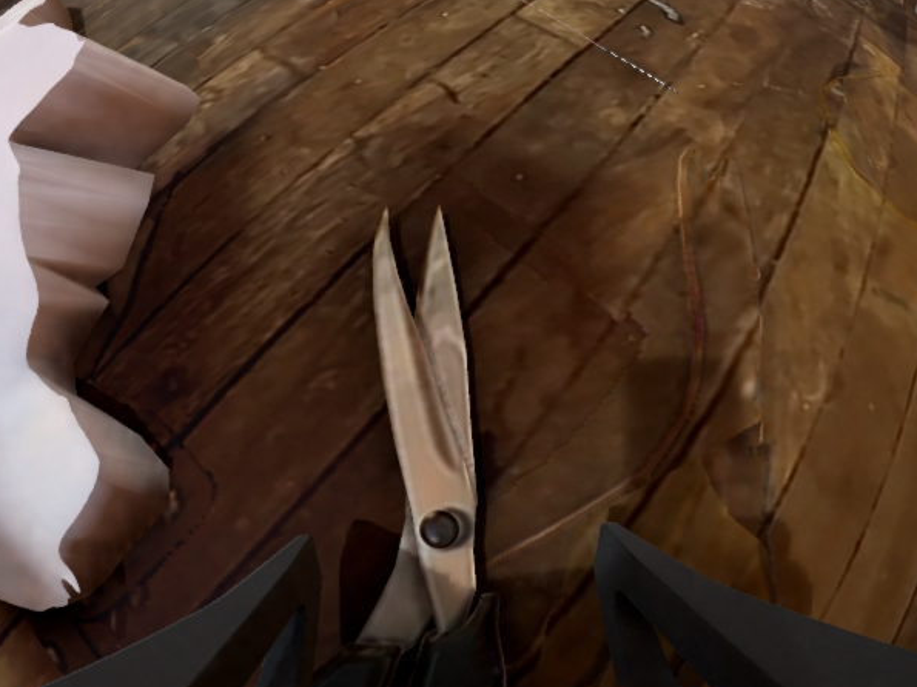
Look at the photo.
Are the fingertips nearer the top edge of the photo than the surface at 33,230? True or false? False.
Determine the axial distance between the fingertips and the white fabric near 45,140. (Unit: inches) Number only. 2.5
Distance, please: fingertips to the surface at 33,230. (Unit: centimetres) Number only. 14.5
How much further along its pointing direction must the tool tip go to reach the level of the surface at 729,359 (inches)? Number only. 1.7
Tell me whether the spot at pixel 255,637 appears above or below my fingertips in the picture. Below.
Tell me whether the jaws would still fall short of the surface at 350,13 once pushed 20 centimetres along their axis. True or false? False.
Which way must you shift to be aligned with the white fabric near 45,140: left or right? left
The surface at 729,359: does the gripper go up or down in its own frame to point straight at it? up
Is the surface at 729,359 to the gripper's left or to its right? right
